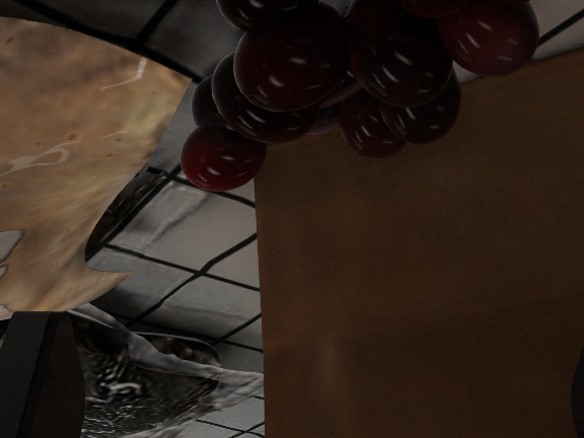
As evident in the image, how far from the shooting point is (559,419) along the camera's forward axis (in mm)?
195

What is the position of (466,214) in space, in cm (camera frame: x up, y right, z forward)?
(0.1, 4.2, 22.3)

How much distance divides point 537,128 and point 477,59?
5.3 cm

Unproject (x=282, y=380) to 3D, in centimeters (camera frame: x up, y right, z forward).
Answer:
(-4.0, -0.2, 22.9)

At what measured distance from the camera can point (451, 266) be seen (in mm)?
220

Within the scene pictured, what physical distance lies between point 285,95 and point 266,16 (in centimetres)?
1.5

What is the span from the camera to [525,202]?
0.714 feet

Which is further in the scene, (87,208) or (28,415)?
(87,208)

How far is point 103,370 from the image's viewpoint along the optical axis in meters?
0.339

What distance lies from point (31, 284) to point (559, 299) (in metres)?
0.133

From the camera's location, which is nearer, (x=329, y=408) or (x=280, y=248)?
(x=329, y=408)

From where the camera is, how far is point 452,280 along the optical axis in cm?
21.9

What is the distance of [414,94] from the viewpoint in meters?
0.180

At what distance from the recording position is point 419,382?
0.699 feet

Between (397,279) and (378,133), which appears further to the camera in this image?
(397,279)

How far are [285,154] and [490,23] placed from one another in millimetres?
92

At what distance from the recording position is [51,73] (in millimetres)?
185
